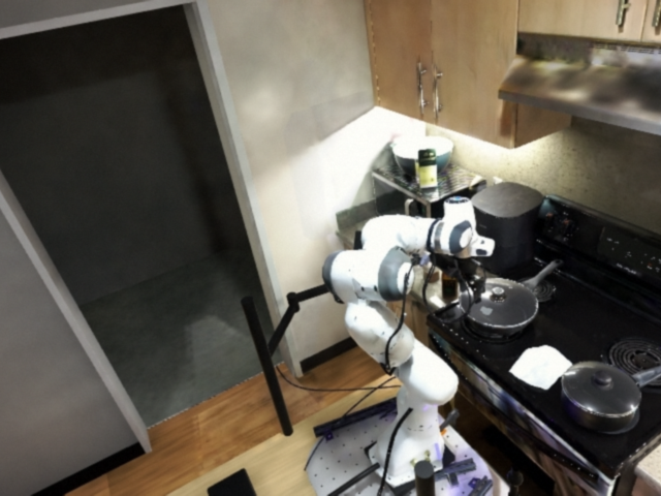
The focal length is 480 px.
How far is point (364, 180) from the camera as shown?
2475 millimetres

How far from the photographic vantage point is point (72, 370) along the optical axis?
85.46 inches

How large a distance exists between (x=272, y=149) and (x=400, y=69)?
0.657 metres

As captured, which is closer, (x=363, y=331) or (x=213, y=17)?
(x=363, y=331)

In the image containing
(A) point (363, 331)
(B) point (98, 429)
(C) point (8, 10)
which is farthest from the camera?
(B) point (98, 429)

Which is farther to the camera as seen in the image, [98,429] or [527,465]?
[98,429]

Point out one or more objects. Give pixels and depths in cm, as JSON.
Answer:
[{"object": "cabinet door", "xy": [394, 47], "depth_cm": 200.2}, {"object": "black saucepan", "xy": [595, 425], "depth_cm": 126.0}, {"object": "glass lid", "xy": [595, 381], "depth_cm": 128.3}]

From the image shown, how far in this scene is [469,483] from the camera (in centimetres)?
132.0

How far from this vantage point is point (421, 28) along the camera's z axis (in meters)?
1.807

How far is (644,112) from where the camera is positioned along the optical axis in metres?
1.068

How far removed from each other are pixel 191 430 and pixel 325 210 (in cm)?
143.0

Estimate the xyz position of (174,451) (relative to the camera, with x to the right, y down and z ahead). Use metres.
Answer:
(-0.833, 1.082, 2.556)

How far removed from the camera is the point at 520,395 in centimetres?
142.9

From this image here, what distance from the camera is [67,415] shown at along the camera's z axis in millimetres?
2258

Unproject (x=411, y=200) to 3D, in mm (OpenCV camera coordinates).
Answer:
(366, -212, 2134)

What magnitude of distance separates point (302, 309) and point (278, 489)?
1.305 meters

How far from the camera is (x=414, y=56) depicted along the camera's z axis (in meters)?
1.906

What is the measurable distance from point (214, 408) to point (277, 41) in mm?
1994
